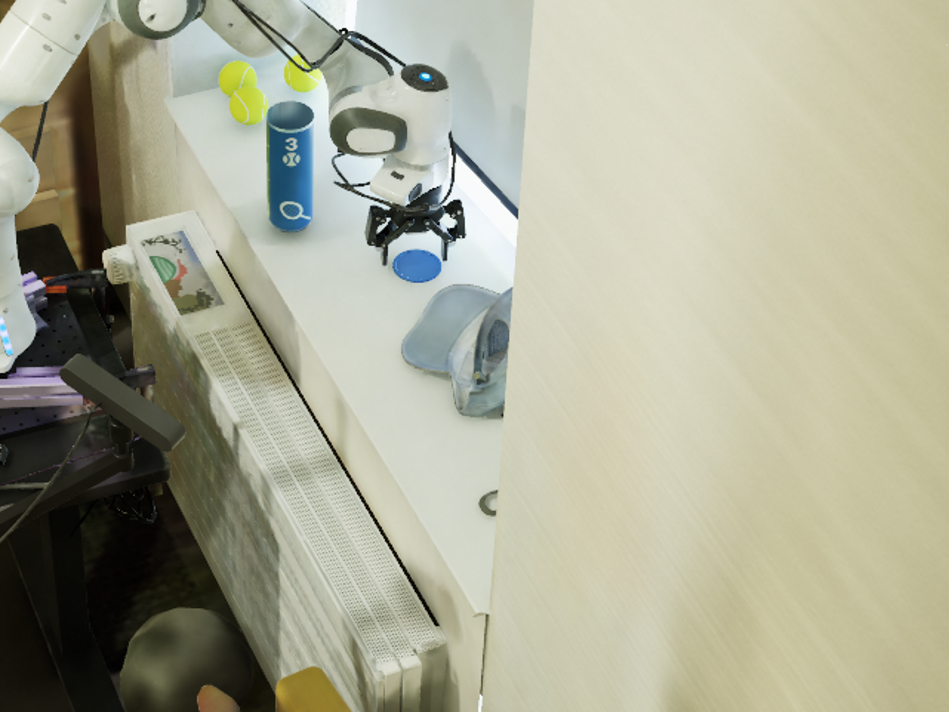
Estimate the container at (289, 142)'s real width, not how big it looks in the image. About 0.07m
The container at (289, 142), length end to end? About 0.21m
